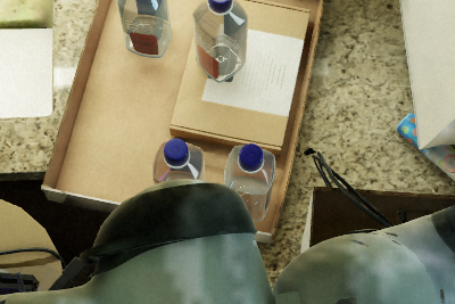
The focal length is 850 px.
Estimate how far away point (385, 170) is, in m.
1.23
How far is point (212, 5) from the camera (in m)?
1.07
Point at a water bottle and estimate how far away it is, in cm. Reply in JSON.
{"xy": [152, 15], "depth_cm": 114.3}
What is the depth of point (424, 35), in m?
1.14
